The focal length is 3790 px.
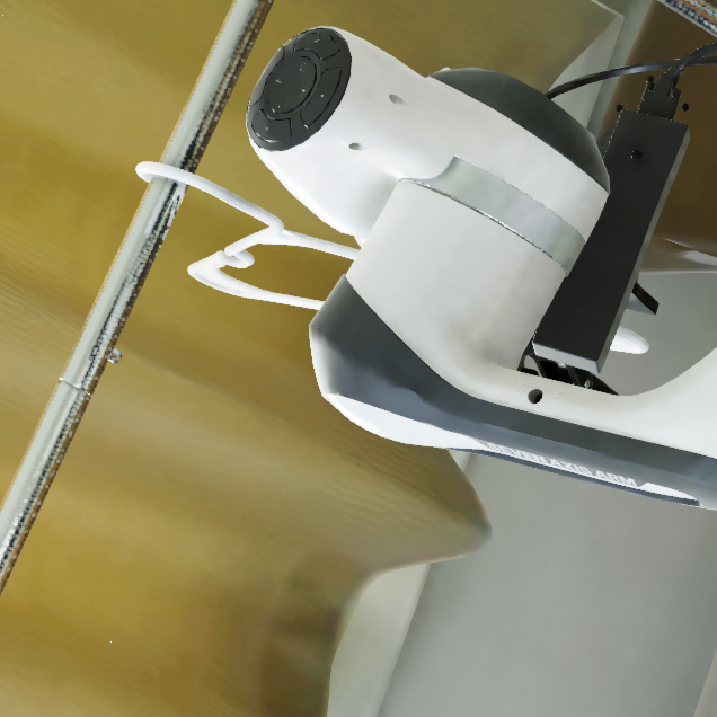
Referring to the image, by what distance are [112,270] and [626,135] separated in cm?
34.7

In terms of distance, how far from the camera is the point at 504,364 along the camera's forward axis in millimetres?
1848

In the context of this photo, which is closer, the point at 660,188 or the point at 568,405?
the point at 568,405

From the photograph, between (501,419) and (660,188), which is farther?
(660,188)

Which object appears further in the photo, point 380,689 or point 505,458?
point 380,689

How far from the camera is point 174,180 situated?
7.138 feet

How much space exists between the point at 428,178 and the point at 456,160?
1.7 cm

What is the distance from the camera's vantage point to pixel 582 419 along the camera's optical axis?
1.78 meters

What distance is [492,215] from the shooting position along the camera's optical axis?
183.8 centimetres

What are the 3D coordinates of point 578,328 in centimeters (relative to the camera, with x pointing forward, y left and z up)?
(195.6, -11.4, 1.5)

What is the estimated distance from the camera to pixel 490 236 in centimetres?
183.7

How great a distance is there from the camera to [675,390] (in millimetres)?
1759

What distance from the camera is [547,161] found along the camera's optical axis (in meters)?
1.84

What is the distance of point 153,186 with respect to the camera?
217.6 centimetres

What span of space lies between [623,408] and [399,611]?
5.983 feet

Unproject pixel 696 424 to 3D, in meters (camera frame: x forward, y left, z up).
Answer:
(1.748, -0.156, -0.031)

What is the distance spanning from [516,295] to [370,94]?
0.406 feet
